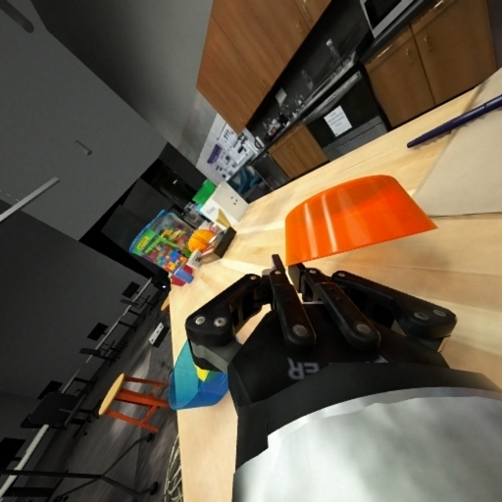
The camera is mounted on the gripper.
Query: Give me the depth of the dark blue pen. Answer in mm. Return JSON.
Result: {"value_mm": 220}
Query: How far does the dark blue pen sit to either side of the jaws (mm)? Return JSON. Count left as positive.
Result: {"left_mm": -195}
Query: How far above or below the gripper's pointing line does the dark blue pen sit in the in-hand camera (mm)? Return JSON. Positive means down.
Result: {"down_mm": -130}
